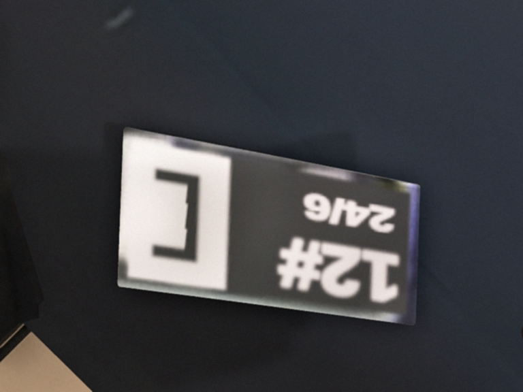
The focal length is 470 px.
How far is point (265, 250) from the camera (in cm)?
9.1
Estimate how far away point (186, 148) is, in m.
0.091
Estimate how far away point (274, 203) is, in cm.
9.1
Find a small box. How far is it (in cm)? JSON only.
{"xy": [265, 214], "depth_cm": 9.1}
